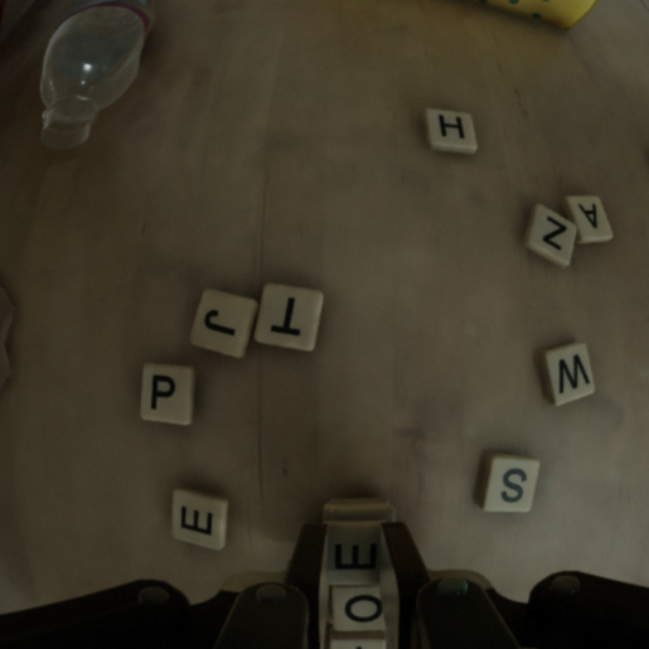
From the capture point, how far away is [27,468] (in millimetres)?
114

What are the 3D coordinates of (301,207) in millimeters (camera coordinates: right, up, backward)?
(-8, 41, -124)

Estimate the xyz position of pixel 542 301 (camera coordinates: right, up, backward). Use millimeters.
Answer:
(76, 10, -114)

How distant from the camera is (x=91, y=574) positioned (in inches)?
4.15

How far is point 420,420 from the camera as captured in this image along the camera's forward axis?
0.110 m

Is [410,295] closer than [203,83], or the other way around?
[410,295]

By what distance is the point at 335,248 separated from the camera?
121 mm

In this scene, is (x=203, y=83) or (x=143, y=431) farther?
(x=203, y=83)

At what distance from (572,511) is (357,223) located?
0.428 ft

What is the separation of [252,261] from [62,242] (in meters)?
0.092

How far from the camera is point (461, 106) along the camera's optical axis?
129 millimetres

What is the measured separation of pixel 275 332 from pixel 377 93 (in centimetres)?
10.7

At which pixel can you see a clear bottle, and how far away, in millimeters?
[100, 67], 110 millimeters

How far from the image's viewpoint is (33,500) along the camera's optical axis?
112 mm

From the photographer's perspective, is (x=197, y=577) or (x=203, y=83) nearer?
(x=197, y=577)

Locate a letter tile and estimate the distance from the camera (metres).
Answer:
(594, 228), 0.112 metres

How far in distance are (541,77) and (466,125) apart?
70 millimetres

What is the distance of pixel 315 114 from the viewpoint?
131mm

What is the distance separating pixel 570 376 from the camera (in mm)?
104
